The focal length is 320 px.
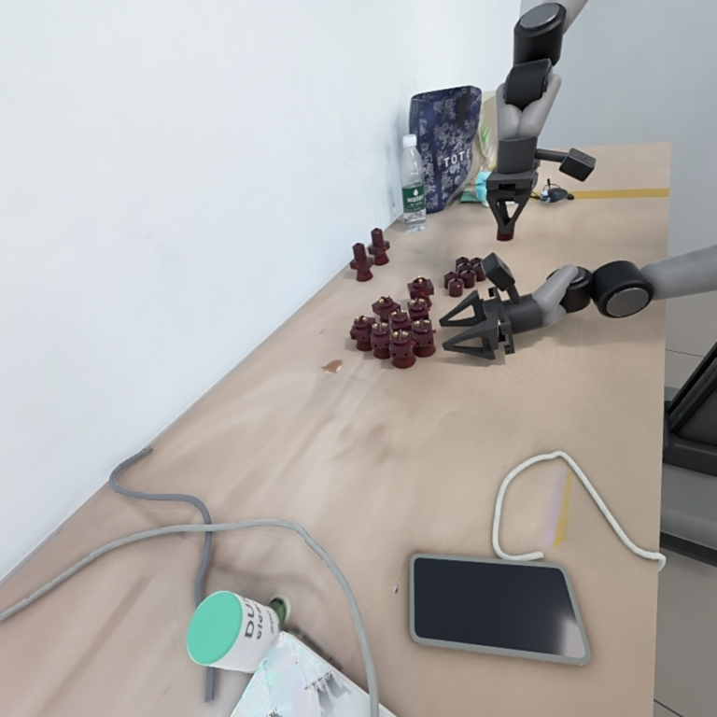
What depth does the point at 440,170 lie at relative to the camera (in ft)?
2.990

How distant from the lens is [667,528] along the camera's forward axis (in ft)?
2.595

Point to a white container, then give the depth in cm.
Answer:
(244, 640), 27.0 cm

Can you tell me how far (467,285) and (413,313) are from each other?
0.571 feet

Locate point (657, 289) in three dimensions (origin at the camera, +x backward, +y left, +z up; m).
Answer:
(-0.427, -0.395, 0.090)

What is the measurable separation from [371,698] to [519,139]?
67.0 cm

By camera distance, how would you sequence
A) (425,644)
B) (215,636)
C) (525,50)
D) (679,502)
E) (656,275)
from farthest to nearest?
(679,502) > (525,50) > (656,275) > (425,644) > (215,636)

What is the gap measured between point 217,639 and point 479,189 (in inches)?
44.33

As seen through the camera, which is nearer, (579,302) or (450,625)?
(450,625)

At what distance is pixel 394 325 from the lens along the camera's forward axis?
566 millimetres

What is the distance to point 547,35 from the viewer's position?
1.430ft

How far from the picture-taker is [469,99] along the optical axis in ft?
2.688

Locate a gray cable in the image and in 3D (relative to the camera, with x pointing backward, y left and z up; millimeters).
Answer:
(113, 475), at (-479, 363, -173)

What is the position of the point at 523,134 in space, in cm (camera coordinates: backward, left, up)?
(-47.5, -24.2, 32.8)

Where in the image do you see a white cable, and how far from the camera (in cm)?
(602,508), 34.7 cm

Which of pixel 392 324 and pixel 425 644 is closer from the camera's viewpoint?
pixel 425 644

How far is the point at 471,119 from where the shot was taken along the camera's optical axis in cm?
85.3

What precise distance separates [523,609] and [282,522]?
25.1 cm

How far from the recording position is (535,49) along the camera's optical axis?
0.449 metres

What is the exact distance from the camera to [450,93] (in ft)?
2.991

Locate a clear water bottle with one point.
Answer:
(414, 196)
